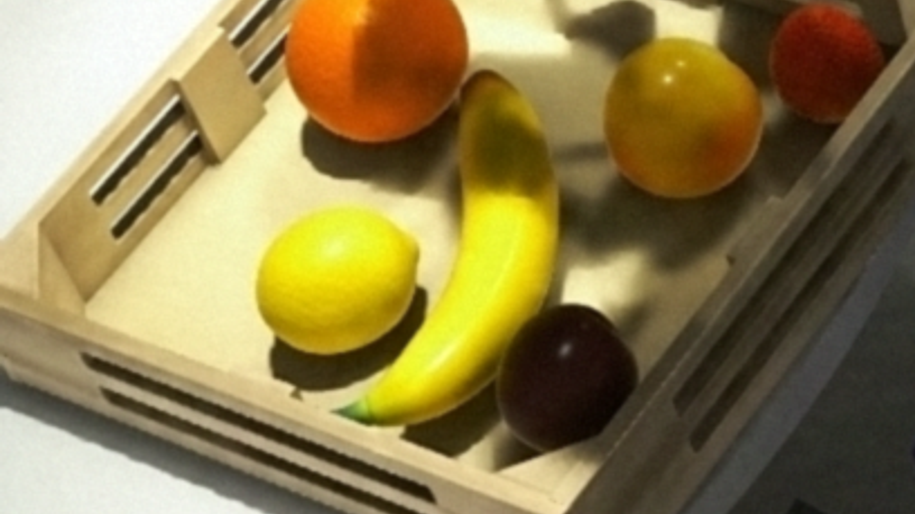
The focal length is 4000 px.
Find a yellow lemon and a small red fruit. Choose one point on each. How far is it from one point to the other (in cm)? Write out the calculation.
Yellow lemon: at (312, 301), depth: about 148.1 cm
Small red fruit: at (835, 57), depth: about 150.3 cm
Offset in the image plane: about 21.4 cm
Depth offset = 150.3 - 148.1 = 2.2 cm
Distance = sqrt(offset in the image plane^2 + depth offset^2) = sqrt(21.4^2 + 2.2^2) = 21.5 cm
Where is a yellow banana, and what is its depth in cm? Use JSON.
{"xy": [449, 371], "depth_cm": 144.3}
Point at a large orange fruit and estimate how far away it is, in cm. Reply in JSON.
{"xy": [389, 61], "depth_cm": 155.1}
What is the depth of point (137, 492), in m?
1.500
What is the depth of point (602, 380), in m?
1.413
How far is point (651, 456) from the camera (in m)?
1.393
